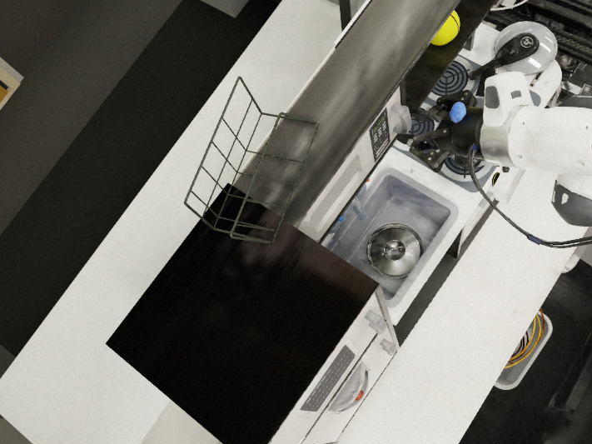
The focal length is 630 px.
the wire basket @ (298, 117) range from camera ... 95 centimetres.
the steel lid @ (377, 244) depth value ... 134 centimetres.
distance between the steel lid @ (377, 244) and the yellow cable @ (539, 336) ... 79 centimetres.
